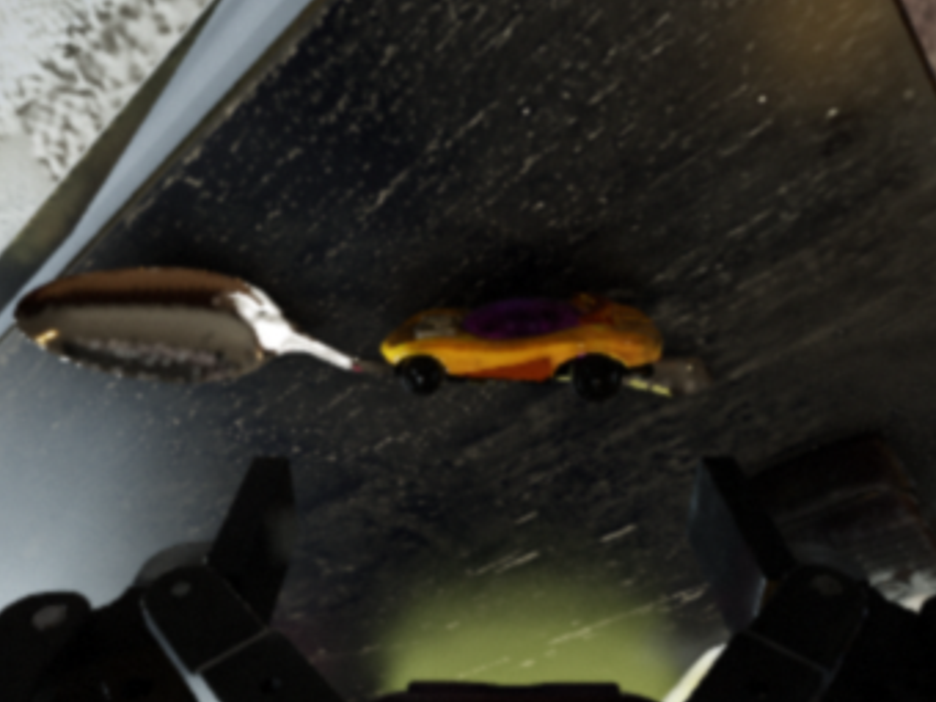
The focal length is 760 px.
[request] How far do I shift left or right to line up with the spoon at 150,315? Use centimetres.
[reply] 9.4 to the left
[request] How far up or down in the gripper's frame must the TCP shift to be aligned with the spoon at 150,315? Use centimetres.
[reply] 1.6 up
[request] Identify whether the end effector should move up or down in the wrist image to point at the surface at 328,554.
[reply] down
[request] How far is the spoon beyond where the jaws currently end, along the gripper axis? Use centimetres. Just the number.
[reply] 4.9
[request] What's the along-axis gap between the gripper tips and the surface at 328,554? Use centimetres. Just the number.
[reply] 9.3
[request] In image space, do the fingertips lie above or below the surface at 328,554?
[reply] above
